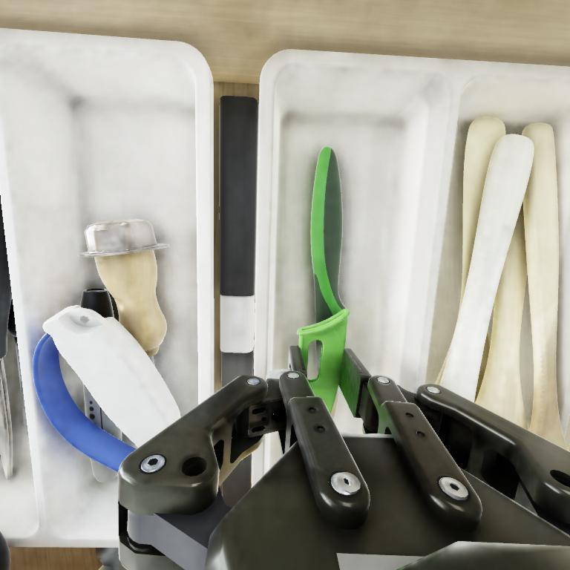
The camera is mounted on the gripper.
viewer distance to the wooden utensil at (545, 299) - 164 mm
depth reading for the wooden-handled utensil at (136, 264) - 157 mm
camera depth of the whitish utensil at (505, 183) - 161 mm
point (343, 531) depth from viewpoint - 58 mm
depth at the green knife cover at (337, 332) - 158 mm
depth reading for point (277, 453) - 213 mm
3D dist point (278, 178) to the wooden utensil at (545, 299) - 176 mm
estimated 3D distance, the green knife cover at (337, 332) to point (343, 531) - 104 mm
